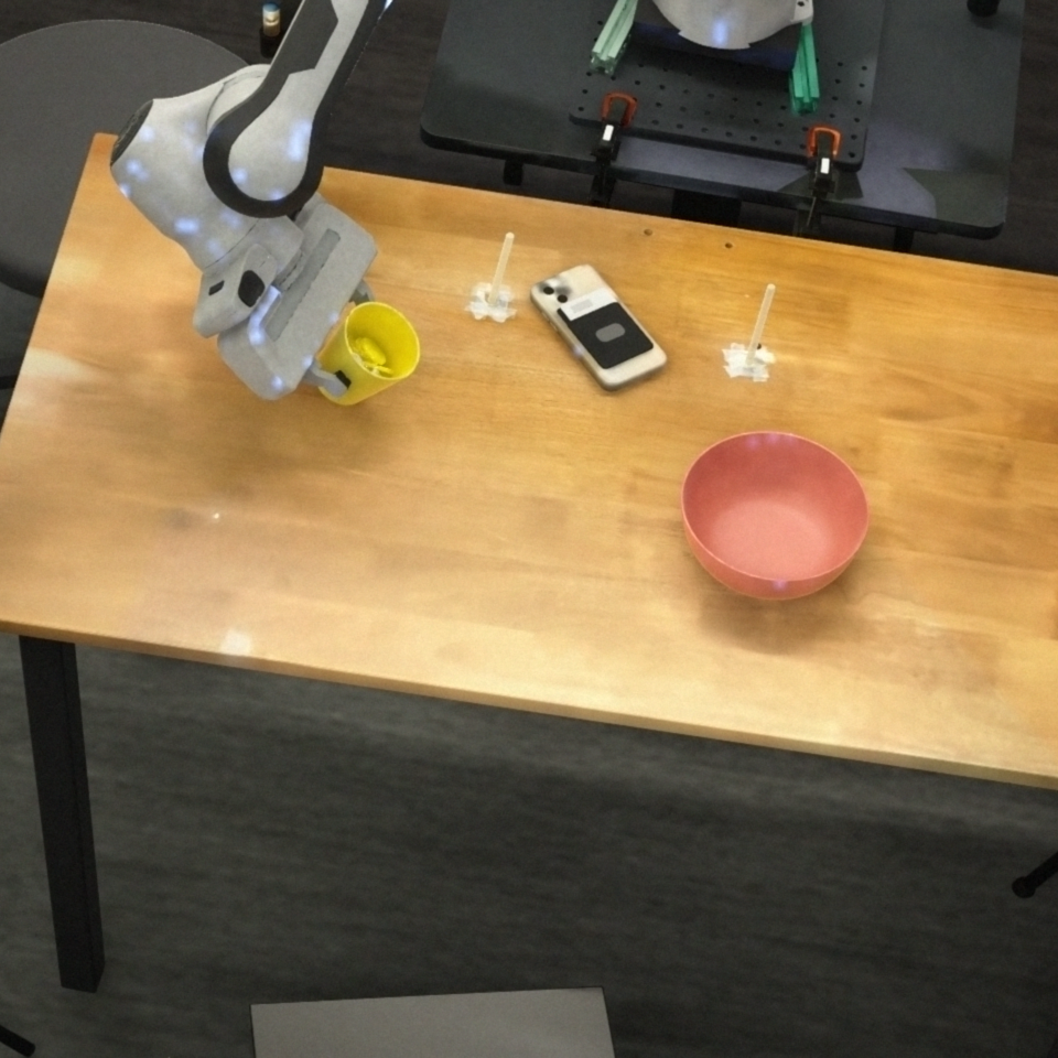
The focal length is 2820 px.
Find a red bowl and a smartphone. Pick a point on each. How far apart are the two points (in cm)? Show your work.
Red bowl: at (734, 504), depth ≈ 258.1 cm
Smartphone: at (604, 346), depth ≈ 267.0 cm
Offset in the image plane ≈ 19.2 cm
Depth offset = 267.0 - 258.1 = 8.9 cm
Straight-line distance = √(offset in the image plane² + depth offset²) = √(19.2² + 8.9²) = 21.2 cm
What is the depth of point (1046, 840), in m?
3.30
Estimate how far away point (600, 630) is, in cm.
248.7
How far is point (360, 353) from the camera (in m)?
2.56
